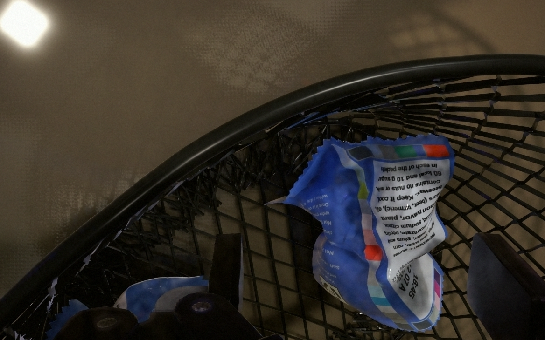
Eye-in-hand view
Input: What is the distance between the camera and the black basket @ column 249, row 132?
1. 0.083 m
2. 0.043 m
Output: 1. 0.083 m
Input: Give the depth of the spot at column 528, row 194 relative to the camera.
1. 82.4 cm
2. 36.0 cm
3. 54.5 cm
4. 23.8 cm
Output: 4. 23.8 cm
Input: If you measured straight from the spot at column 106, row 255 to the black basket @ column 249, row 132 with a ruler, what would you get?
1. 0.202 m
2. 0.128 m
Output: 2. 0.128 m
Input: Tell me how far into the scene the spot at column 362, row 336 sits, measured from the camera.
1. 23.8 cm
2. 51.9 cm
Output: 1. 23.8 cm
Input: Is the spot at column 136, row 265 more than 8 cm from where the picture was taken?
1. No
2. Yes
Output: 2. Yes
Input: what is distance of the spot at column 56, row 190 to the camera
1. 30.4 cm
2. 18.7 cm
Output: 2. 18.7 cm
